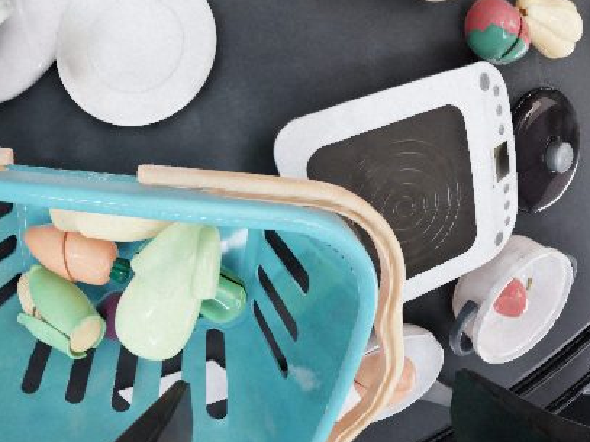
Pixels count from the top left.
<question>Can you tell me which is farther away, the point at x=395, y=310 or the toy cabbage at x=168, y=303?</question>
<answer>In this photo, of the point at x=395, y=310 and the toy cabbage at x=168, y=303, the more distant one is the toy cabbage at x=168, y=303.</answer>
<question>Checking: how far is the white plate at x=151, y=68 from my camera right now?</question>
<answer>Measured from the camera, the white plate at x=151, y=68 is 200 mm away.</answer>
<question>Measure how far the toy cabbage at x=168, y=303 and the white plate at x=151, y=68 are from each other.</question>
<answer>Measured point to point, the toy cabbage at x=168, y=303 and the white plate at x=151, y=68 are 137 mm apart.</answer>
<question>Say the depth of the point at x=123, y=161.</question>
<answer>The camera depth at the point at x=123, y=161 is 221 mm.</answer>
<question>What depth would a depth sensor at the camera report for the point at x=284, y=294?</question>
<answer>From the viewpoint of this photo, the point at x=284, y=294 is 212 mm away.</answer>
